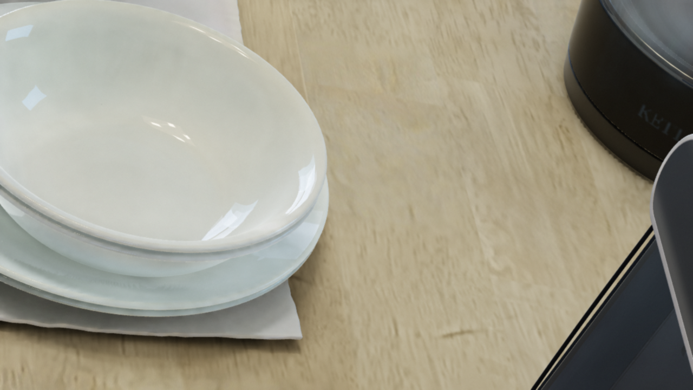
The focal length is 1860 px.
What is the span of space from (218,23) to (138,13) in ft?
0.33

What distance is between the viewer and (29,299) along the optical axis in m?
0.64

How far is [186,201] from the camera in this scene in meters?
0.68

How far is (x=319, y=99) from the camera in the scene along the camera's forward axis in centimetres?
79.0

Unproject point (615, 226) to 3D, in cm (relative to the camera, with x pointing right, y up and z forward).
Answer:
(11.4, -1.3, 78.7)

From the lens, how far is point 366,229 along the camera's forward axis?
28.81 inches

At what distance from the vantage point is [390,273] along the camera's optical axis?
28.16 inches

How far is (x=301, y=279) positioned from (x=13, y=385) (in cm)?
13.0

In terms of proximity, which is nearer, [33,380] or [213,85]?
[33,380]

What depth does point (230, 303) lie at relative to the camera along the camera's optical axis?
0.64 m

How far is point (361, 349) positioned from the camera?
0.68 m

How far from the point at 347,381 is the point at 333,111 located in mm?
161

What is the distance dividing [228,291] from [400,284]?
3.63 inches

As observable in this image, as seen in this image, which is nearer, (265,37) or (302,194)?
(302,194)

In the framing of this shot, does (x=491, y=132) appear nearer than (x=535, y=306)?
No

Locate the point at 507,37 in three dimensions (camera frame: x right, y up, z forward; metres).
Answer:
(0.076, 0.074, 0.878)

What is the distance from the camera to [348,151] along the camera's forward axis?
0.77m

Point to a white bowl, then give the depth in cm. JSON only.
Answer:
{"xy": [170, 96], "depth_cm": 71.2}
